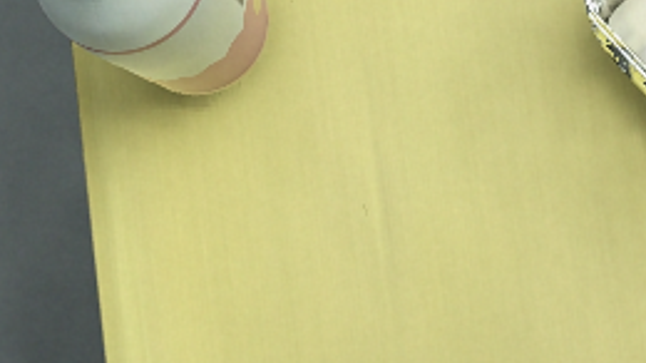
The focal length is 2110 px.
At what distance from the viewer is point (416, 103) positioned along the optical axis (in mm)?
882

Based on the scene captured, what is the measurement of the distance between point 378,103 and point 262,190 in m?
0.061

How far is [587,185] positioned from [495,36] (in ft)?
0.241

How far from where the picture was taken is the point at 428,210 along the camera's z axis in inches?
34.53

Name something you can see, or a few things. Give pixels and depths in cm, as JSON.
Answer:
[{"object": "bottle", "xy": [214, 41], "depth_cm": 81.5}]

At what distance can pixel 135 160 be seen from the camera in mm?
900

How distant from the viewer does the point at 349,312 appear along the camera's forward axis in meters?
0.879

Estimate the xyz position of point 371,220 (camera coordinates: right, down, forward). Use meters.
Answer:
(0.020, 0.016, 0.881)

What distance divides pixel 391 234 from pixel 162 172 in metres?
0.102

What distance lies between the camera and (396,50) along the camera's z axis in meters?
0.886

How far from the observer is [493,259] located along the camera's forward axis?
2.856 feet

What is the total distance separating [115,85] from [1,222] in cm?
79.7

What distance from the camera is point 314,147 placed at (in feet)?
2.912

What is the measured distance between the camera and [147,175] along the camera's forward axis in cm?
89.9

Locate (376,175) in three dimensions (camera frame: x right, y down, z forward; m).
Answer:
(0.022, -0.003, 0.882)
